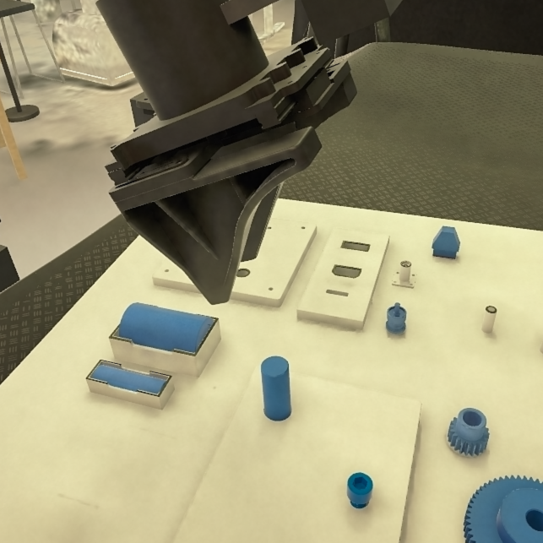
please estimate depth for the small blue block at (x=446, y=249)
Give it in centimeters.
47.2 cm.
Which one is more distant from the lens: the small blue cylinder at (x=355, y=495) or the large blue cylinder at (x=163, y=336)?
The large blue cylinder.
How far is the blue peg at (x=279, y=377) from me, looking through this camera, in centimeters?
31.7 cm.
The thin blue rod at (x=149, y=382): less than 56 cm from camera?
Yep.
